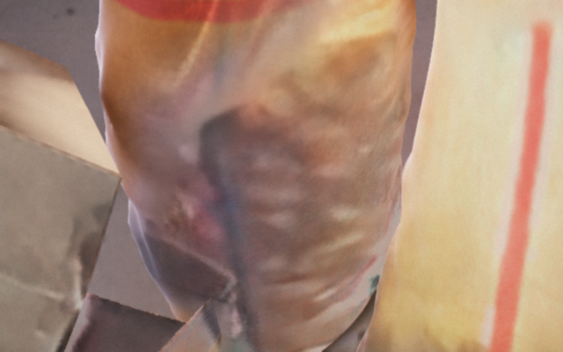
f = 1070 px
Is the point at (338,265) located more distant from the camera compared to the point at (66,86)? yes
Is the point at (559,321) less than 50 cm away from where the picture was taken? no
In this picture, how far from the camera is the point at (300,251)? 101.3 cm
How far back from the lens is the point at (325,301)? 108.8 cm
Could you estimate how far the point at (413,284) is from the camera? 76.7 cm
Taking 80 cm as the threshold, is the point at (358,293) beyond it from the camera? yes
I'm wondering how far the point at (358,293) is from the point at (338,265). 7.7 cm
